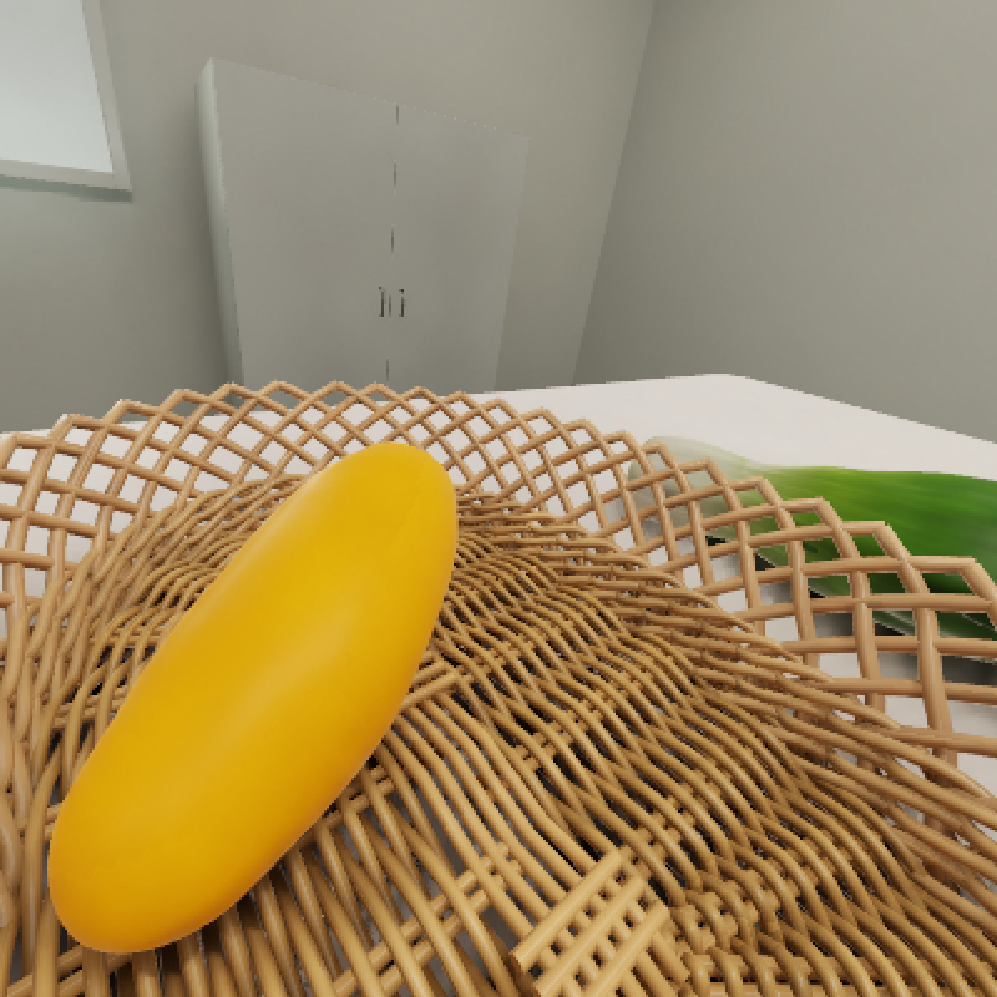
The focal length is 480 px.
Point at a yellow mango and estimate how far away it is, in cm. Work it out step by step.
Pixel: (315, 659)
Opposite edges: (172, 632), (353, 777)
Apparent span = √((353 - 172)² + (777 - 632)²) = 232 px
Actual span ≈ 4.3 cm
Distance from the camera = focal length × actual span / apparent span = 480 × 4.3 / 232 = 8.9 cm
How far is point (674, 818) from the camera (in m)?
0.10
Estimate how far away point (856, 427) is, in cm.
45.6
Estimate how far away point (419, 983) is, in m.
0.08
